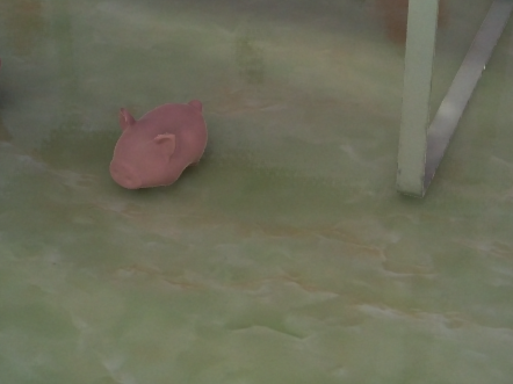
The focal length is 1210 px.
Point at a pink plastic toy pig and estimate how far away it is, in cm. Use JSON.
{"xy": [164, 128], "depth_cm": 51.9}
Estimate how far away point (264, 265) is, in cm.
48.6
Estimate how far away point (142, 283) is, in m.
0.47
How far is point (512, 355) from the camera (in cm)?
44.7
